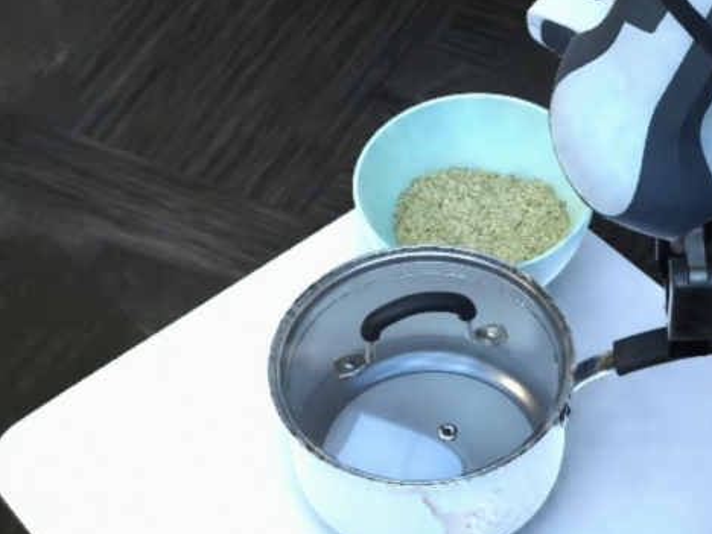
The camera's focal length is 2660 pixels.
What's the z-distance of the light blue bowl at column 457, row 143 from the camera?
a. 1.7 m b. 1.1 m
a.
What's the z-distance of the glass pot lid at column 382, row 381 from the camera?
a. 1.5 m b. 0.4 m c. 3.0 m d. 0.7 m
a.
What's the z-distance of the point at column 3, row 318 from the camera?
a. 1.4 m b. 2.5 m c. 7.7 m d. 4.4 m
b.
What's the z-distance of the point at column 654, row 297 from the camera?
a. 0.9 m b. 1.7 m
b.
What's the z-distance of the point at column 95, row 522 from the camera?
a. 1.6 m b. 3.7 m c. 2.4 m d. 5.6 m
a.
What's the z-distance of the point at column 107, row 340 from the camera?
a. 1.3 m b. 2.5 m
b.
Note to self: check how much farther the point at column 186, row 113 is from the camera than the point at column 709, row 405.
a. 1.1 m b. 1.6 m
a.
